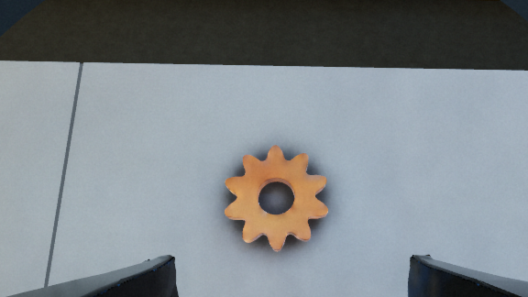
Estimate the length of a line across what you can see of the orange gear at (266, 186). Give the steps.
Real size ~ 5.6 cm
Edges: (243, 156), (309, 239)
Size in pixels = sqrt((309 - 243)**2 + (239 - 156)**2) = 106 px
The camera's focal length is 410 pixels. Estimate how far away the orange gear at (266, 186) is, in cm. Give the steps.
Depth = focal length * real size / size in pixels = 410 * 5.6 / 106 = 21.7 cm
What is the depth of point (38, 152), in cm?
23.3
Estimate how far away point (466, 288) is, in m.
0.080
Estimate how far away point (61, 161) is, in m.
0.231
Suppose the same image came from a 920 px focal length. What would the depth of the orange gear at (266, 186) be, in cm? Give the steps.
Depth = focal length * real size / size in pixels = 920 * 5.6 / 106 = 48.6 cm
